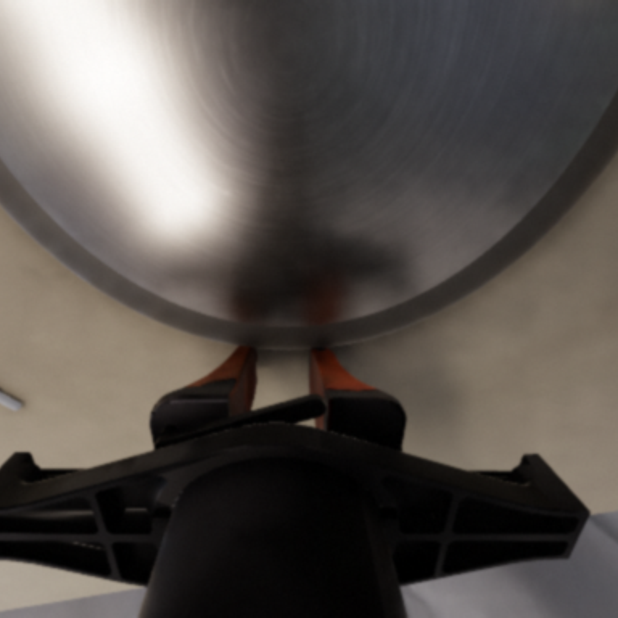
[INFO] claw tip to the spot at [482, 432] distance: 14.6 cm
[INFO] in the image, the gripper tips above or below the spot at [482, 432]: above
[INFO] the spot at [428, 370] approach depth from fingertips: 0.9 cm
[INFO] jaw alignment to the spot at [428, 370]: right: 8.2 cm, down: 1.1 cm
